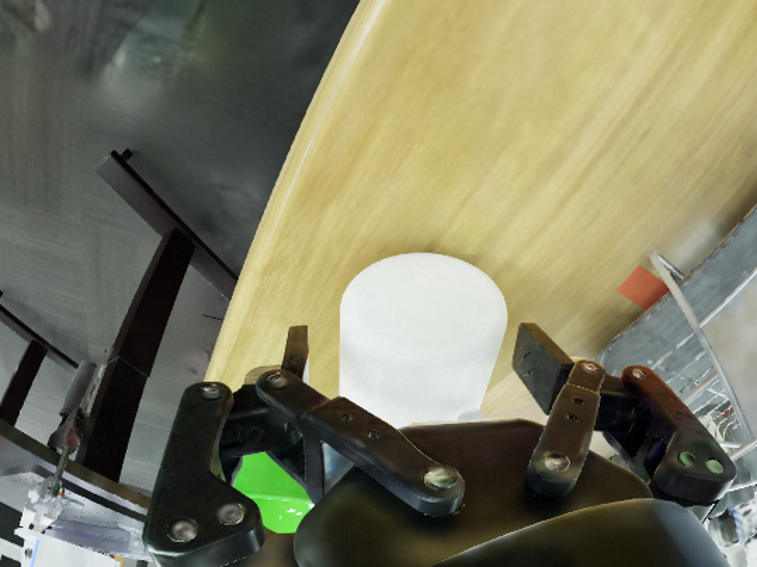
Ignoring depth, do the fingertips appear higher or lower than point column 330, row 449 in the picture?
higher
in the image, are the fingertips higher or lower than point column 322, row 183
lower
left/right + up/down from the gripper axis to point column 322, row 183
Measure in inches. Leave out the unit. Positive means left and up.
1.5, 2.4
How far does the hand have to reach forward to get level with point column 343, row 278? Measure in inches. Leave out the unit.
1.0
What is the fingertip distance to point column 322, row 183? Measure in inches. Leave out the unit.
2.9
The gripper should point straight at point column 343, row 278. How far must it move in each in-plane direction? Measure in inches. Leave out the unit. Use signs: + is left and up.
1.1, 0.6
